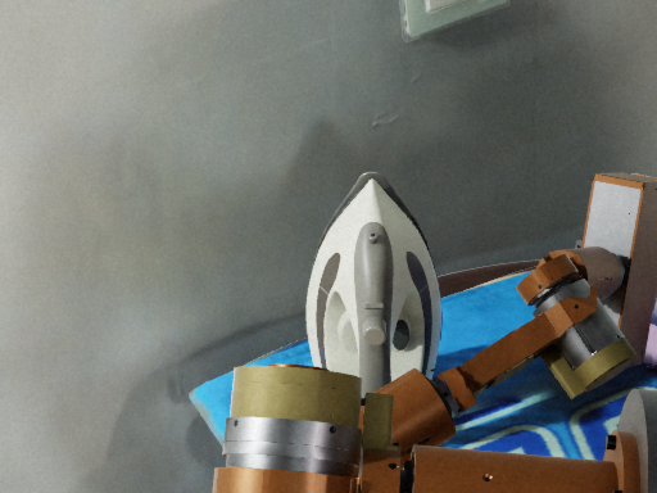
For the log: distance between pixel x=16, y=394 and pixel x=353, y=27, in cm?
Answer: 49 centimeters
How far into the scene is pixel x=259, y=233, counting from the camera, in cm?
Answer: 234 centimeters
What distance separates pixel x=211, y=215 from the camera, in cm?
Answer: 230 centimeters
